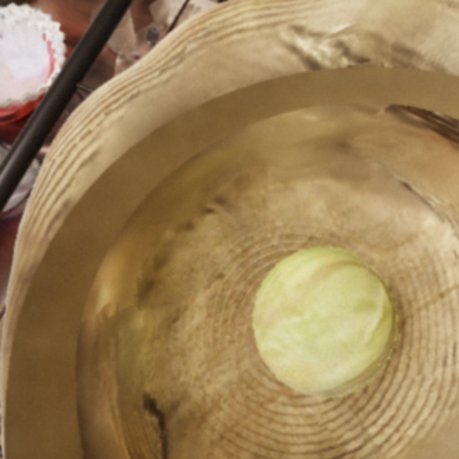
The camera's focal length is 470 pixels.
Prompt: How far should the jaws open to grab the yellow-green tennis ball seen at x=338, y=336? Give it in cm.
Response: 6.0 cm

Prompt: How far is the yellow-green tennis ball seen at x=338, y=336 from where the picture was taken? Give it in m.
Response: 0.182 m

